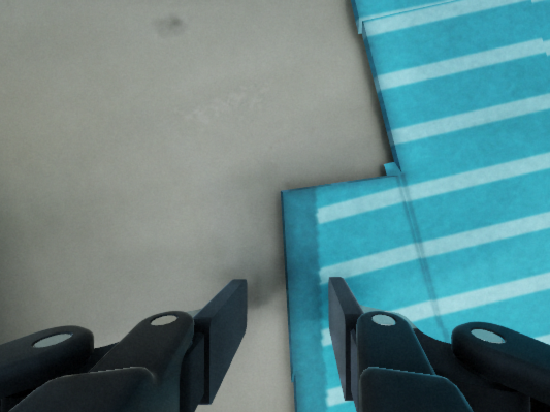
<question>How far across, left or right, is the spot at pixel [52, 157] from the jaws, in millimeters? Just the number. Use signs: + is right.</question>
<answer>-113</answer>
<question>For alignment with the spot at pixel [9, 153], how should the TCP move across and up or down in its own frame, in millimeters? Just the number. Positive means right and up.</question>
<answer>(-133, 65)</answer>
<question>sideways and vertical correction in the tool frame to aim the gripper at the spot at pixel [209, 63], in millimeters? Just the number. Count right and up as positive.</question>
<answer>(-39, 109)</answer>
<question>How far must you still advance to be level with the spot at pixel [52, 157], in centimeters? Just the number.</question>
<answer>1.0</answer>
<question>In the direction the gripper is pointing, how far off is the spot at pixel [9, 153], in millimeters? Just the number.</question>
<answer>10</answer>
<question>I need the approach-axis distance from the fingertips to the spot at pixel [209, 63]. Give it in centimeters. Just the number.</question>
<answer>1.2</answer>
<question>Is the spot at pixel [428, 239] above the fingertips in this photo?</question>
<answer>yes</answer>
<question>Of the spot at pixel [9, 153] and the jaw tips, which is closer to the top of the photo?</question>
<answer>the spot at pixel [9, 153]</answer>
